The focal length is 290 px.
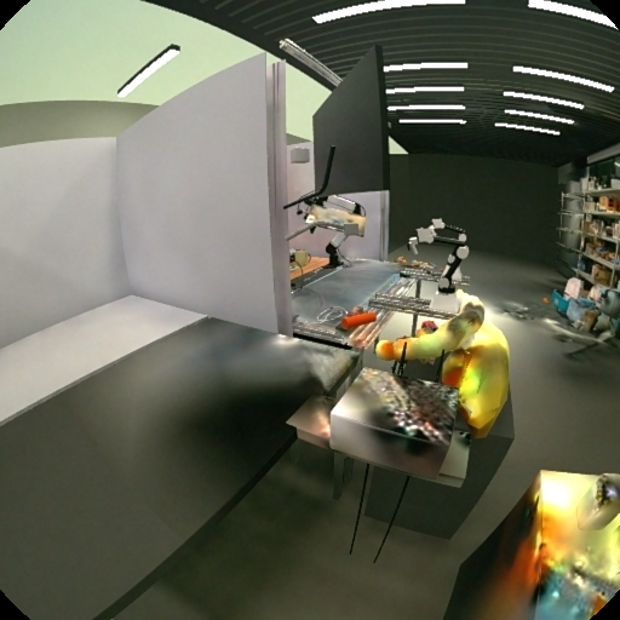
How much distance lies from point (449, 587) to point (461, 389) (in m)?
0.804

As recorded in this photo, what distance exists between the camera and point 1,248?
73.7 centimetres

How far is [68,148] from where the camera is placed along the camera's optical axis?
910mm

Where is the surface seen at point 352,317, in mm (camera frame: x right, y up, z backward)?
(135, -25, -895)

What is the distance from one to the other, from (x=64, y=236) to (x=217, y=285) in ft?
3.008

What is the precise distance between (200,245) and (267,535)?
1.179 meters

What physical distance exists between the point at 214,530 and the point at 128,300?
47.78 inches

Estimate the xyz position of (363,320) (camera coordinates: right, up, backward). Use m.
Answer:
(0.172, -0.033, -0.907)

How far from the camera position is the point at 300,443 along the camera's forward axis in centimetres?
141.4

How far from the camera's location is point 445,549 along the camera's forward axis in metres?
0.764

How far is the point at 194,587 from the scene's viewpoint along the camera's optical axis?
2.093ft

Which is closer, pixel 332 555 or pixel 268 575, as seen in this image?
pixel 268 575

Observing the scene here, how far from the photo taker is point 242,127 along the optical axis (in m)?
0.749

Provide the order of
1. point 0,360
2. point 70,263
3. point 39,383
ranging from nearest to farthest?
point 39,383 → point 0,360 → point 70,263

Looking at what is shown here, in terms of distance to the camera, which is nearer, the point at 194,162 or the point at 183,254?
the point at 194,162

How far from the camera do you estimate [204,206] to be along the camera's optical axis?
0.932 metres

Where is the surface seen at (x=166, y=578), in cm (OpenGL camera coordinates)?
(-54.4, -101.7, -65.0)

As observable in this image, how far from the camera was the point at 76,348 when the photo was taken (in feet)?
2.728

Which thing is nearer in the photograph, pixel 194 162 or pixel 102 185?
pixel 194 162

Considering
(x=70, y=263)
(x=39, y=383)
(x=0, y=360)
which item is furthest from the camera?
(x=70, y=263)

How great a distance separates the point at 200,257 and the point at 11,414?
0.861 metres

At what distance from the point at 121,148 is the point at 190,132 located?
642 mm

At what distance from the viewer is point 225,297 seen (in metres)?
1.017
